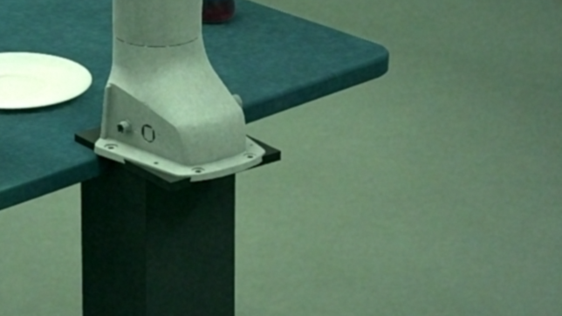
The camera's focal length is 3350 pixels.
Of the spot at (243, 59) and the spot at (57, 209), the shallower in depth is the spot at (243, 59).
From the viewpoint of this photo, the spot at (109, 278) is 4.2 m away.
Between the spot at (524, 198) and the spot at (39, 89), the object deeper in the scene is the spot at (524, 198).
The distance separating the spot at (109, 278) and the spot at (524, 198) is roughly 1.8 m.
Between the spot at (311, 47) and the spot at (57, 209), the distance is 1.4 m.
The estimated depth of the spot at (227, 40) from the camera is 4.6 m.
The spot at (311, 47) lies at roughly 4.5 m from the camera.
